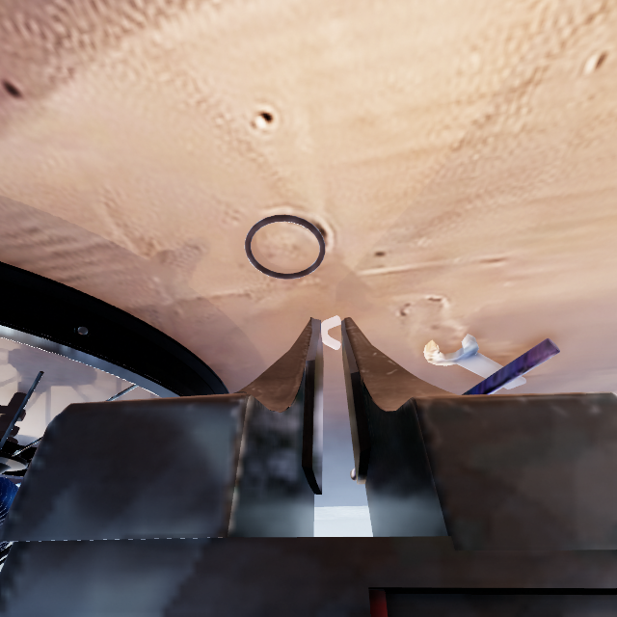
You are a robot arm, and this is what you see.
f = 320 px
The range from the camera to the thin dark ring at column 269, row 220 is 114 mm.
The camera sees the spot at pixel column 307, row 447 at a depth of 79 mm.
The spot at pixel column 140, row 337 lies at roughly 167 mm from the camera.
